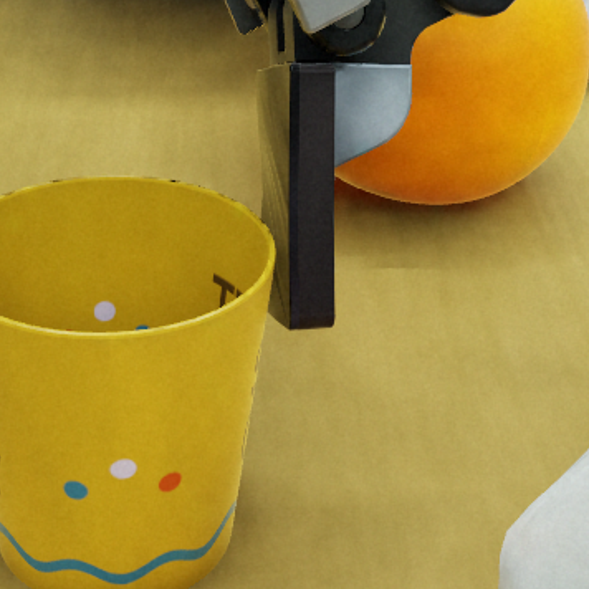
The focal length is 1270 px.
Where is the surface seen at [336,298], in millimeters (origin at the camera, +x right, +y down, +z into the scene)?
(9, 1, 268)

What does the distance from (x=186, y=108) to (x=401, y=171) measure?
0.085 metres

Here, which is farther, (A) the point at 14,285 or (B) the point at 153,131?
(B) the point at 153,131

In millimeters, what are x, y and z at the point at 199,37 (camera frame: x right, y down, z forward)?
(-29, -78, 395)

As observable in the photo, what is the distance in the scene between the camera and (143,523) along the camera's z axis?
0.587 ft

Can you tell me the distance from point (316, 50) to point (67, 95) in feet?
0.608

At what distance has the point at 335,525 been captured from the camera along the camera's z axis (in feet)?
0.678

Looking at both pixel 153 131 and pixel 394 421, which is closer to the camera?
pixel 394 421

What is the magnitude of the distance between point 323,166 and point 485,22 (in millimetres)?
108

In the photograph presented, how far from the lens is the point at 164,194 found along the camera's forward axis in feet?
0.651

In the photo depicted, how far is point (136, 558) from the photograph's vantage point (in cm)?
18.3

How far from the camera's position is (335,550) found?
0.201 meters

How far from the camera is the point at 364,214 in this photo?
30.1cm

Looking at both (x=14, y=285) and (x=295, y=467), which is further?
(x=295, y=467)

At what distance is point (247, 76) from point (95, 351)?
222 millimetres

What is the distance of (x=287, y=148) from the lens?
0.179 metres

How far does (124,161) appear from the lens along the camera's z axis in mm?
319
